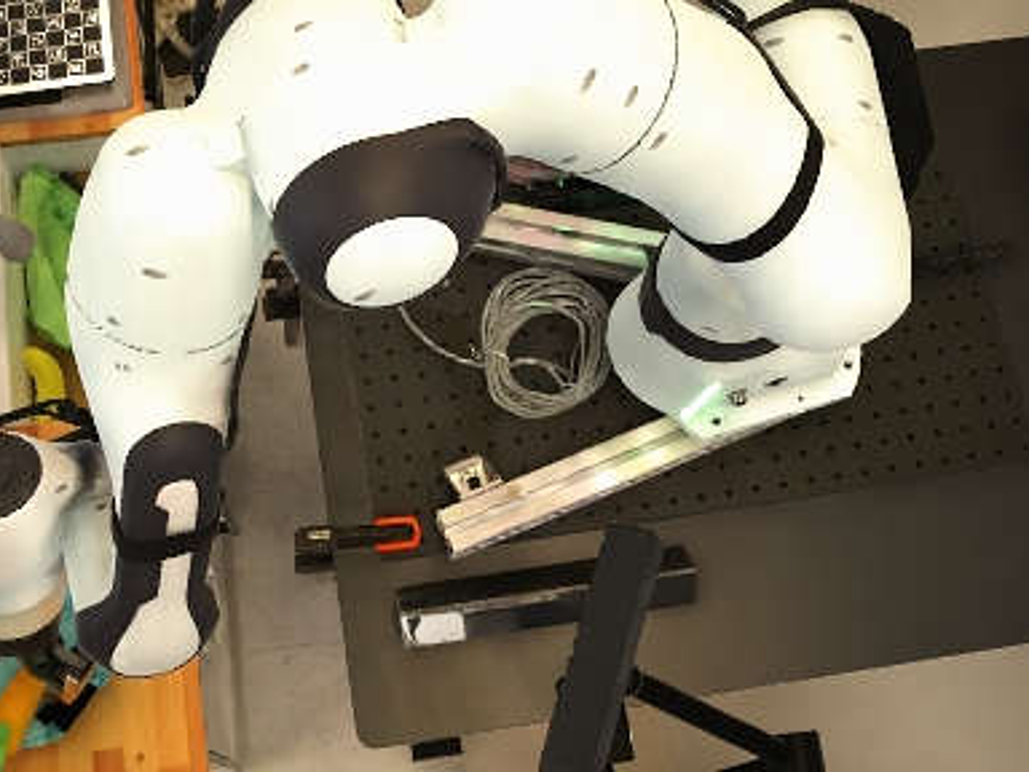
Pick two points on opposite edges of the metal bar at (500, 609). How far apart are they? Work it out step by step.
True size ≈ 5.1 cm
Opposite edges: (495, 573), (504, 632)
Size in pixels = √((504 - 495)² + (632 - 573)²) = 60 px
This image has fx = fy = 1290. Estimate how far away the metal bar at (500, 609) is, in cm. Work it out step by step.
Distance = focal length · true size / size in pixels = 1290 · 5.1 / 60 = 109.6 cm
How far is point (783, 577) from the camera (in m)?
1.15
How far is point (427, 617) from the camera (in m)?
1.11
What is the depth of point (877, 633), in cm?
113.7
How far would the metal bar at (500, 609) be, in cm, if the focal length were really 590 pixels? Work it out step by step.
Distance = focal length · true size / size in pixels = 590 · 5.1 / 60 = 50.1 cm
